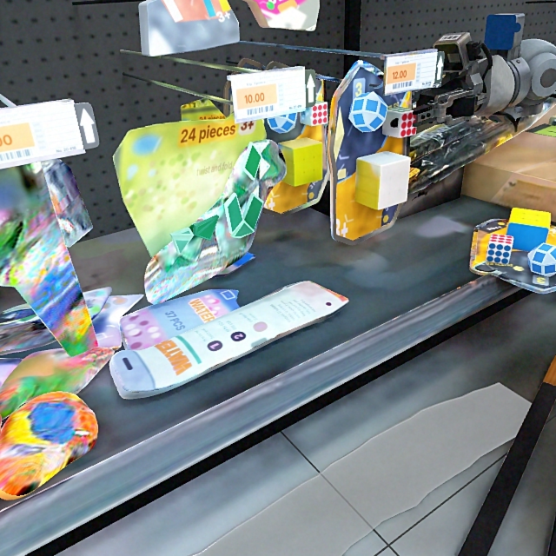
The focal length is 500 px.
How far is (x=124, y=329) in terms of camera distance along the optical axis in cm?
59.6

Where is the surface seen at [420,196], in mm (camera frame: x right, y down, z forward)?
(249, -142, 885)

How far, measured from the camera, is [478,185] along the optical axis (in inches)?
36.77

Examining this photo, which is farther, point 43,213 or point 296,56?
point 296,56

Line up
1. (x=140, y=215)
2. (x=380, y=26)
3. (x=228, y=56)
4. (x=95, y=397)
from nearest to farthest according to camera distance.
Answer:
1. (x=95, y=397)
2. (x=140, y=215)
3. (x=228, y=56)
4. (x=380, y=26)

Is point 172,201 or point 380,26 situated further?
point 380,26

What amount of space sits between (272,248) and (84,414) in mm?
411

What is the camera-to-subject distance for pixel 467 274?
0.699m

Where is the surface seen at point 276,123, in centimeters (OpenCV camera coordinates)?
(-0.2, -22.0, 72.0)

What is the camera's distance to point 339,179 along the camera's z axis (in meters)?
0.642

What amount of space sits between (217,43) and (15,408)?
394 millimetres

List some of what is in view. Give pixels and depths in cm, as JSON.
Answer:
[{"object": "flat grey sheet", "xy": [405, 446], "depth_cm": 62.6}, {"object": "green snake puzzle bag", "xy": [170, 178], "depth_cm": 58.4}, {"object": "white toy card pack", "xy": [140, 371], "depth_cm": 49.8}]

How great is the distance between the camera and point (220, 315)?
616 millimetres

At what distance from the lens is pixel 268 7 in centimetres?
46.9

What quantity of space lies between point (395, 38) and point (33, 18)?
71.3 centimetres

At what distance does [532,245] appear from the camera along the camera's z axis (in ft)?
2.425

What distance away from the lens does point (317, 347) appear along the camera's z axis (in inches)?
22.43

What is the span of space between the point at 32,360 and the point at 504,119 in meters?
0.710
